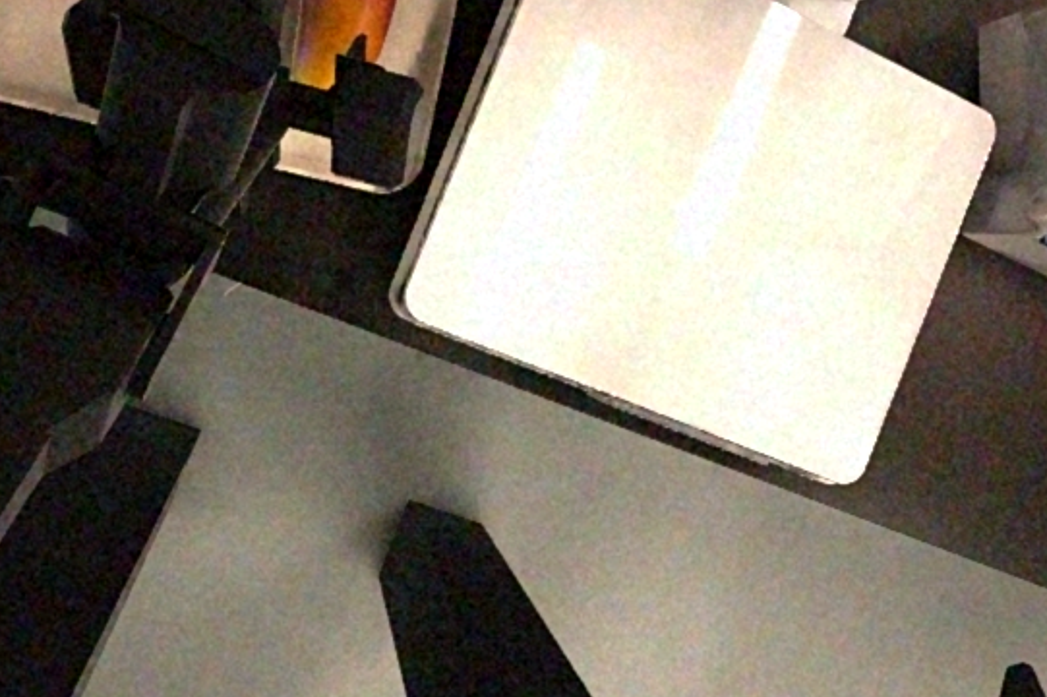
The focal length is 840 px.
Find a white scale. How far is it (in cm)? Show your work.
Location: (568, 217)
Edges: (615, 408), (776, 2)
Size in pixels = sqrt((776 - 615)^2 + (408 - 2)^2) = 437 px
True size: about 30.2 cm
Depth = focal length * true size / size in pixels = 840 * 30.2 / 437 = 58.1 cm
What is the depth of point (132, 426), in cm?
124.1
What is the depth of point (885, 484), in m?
0.725
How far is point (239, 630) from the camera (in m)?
1.397
